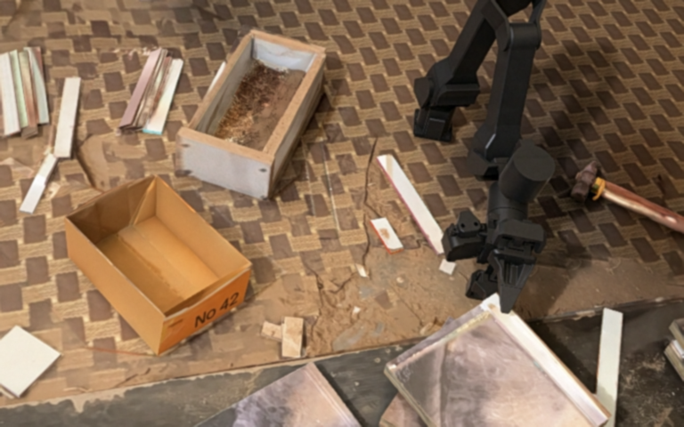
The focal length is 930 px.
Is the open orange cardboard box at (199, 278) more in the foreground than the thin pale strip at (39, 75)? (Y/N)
Y

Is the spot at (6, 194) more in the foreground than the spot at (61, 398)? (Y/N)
N

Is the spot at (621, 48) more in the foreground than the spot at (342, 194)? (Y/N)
N

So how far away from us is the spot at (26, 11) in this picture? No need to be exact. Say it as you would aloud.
one hundred sixty-two centimetres

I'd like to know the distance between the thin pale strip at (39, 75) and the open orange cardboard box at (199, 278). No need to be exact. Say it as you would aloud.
forty-nine centimetres

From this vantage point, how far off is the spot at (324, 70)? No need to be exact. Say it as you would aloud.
one hundred sixty-three centimetres

